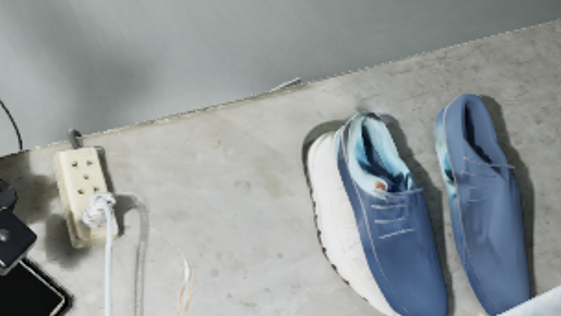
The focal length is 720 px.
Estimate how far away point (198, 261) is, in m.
0.82
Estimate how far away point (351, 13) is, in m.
2.00
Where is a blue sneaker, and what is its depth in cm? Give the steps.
Location: (373, 174)
Opposite edges: (358, 233), (429, 211)
Apparent size = √((429 - 358)² + (233 - 211)²) = 74 px
Physical size ≈ 8.9 cm
Depth = focal length × physical size / apparent size = 720 × 8.9 / 74 = 86.6 cm
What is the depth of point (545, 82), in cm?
114.1
